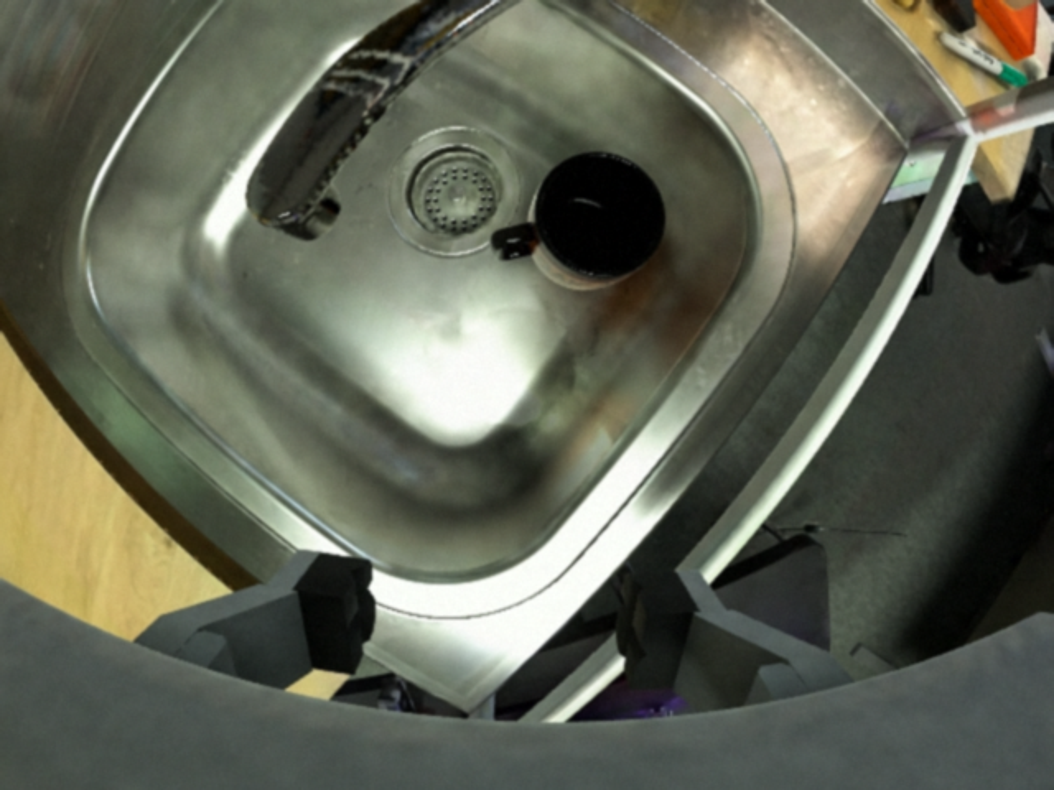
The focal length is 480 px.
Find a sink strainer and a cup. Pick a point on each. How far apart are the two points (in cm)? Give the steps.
Sink strainer: at (461, 181), depth ≈ 41.3 cm
Cup: at (595, 201), depth ≈ 38.8 cm
Difference in the image plane ≈ 12.2 cm
Depth difference = 41.3 − 38.8 = 2.5 cm
Total distance = √(difference in the image plane² + depth difference²) = √(12.2² + 2.5²) = 12.5 cm
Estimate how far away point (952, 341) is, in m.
1.214
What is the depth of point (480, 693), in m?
0.299
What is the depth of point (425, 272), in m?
0.399
